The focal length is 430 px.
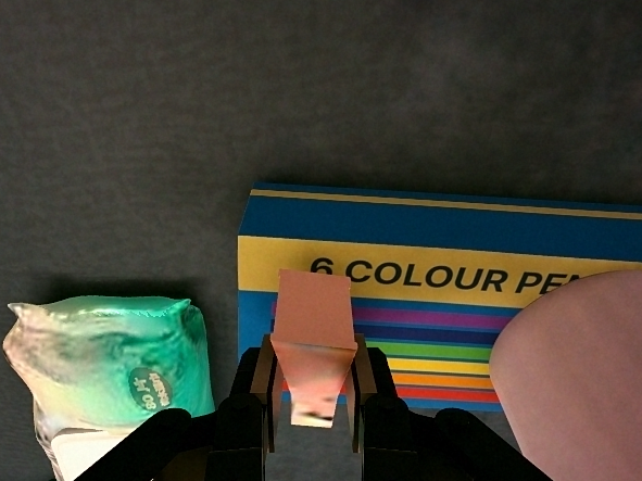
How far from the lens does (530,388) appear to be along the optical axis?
16.4 cm

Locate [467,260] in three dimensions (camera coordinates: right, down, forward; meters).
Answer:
(0.058, 0.008, 0.170)

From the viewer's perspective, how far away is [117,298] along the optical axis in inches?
9.22

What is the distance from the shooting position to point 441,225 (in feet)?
0.597

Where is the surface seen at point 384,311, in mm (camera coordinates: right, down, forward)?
(27, 30, 183)

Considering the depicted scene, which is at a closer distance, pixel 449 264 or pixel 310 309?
pixel 310 309

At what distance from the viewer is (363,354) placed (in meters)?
0.145

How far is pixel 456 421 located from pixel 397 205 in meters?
0.104

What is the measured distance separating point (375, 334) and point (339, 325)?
0.196 ft

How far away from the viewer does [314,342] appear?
0.419 ft

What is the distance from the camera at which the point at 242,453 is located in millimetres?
96

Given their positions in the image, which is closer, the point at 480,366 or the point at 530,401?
the point at 530,401

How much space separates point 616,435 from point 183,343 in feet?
0.611

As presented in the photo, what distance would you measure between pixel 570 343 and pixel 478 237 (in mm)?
51

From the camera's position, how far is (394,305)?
18.2 cm

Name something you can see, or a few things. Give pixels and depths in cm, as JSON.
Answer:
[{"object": "pink block", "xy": [312, 308], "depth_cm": 14.0}]

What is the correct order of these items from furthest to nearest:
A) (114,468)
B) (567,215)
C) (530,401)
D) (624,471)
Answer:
(567,215), (530,401), (624,471), (114,468)

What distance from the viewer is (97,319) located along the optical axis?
21.6 cm
